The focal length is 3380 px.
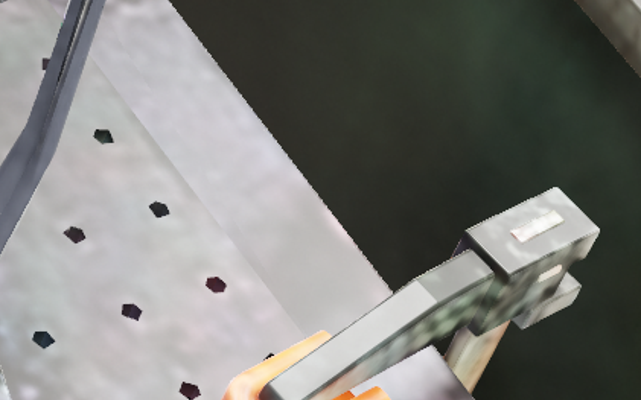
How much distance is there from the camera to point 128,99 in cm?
86.3

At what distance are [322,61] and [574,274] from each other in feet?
0.419

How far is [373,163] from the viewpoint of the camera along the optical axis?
110.1 centimetres

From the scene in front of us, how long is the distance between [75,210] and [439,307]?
0.092 metres

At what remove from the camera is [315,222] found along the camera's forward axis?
0.855 m

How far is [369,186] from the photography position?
1106mm

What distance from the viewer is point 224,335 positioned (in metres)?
0.800

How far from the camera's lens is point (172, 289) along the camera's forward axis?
0.805 meters

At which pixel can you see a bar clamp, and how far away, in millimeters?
[516, 262], 804 millimeters

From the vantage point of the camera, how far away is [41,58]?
0.844 meters

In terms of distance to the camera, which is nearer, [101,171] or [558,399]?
[101,171]

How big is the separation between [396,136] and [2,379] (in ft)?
1.146

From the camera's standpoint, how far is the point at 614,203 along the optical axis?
1.014 metres

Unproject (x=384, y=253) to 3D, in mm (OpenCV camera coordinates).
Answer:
(21, 17, 1108)

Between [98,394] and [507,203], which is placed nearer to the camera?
[98,394]

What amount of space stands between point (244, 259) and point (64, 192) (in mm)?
46

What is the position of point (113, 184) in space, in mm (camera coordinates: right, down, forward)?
(-50, -4, 822)

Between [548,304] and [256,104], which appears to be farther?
[256,104]
